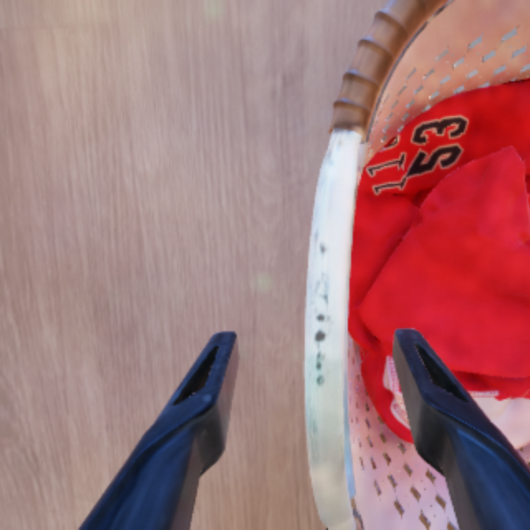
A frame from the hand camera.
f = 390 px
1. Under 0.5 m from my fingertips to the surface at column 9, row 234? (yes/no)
yes
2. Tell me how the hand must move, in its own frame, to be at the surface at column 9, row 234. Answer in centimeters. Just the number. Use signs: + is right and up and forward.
[-20.1, -4.5, 15.8]
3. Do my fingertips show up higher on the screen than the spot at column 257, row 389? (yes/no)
yes
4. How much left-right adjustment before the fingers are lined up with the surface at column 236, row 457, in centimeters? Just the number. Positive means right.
-5.3
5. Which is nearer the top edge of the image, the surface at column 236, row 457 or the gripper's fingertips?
the gripper's fingertips
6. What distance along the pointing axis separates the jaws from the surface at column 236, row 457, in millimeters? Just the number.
99
